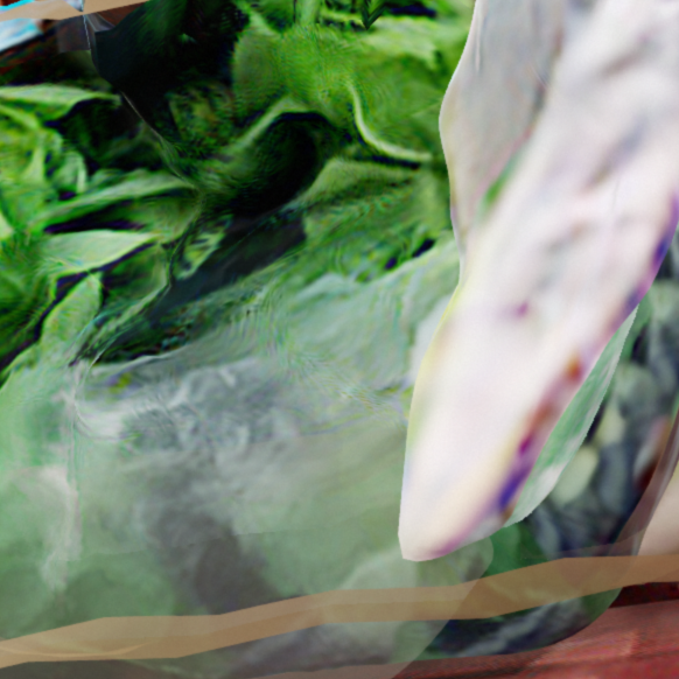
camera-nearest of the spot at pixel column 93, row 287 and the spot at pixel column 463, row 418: the spot at pixel column 463, row 418
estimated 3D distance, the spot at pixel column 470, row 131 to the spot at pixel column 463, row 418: 7.8 cm
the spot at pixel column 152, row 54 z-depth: 53.1 cm
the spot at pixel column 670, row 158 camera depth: 37.1 cm
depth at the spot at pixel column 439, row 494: 36.1 cm
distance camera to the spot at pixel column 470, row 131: 37.4 cm
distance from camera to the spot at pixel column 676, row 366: 50.5 cm
